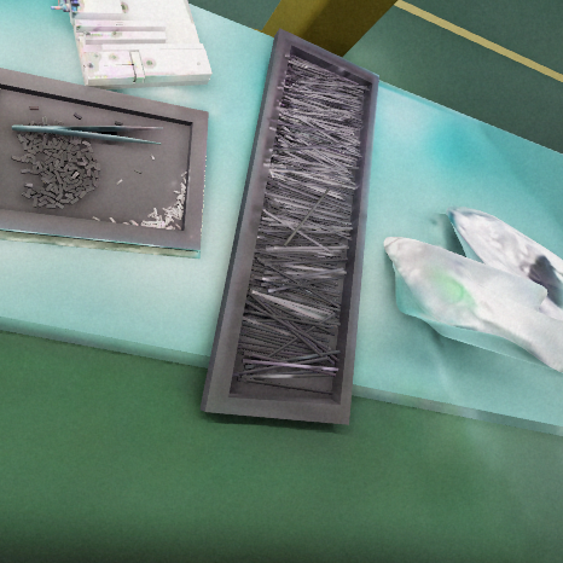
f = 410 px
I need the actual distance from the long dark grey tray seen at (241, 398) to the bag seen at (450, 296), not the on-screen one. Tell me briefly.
Approximately 24.8cm.
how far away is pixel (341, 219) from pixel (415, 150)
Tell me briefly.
About 19.2cm.
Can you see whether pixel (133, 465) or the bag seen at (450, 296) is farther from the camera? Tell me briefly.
The bag seen at (450, 296), it's more distant.
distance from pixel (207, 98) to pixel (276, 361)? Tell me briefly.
~32.2cm
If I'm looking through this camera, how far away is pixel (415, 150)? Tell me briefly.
I'd estimate 63.5cm.
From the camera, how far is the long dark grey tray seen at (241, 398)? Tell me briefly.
Its depth is about 44.0cm.
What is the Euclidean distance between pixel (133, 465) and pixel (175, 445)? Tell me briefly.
~4.1cm
